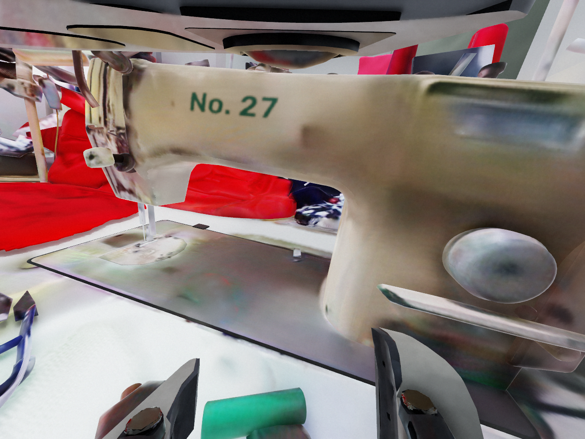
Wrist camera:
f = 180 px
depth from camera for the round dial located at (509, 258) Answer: 10.1 centimeters
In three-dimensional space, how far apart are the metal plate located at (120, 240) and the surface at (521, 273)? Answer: 41.7 centimeters
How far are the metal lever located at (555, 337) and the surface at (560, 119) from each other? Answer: 12.0 centimeters
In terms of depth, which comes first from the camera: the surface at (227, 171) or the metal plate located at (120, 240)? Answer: The metal plate located at (120, 240)
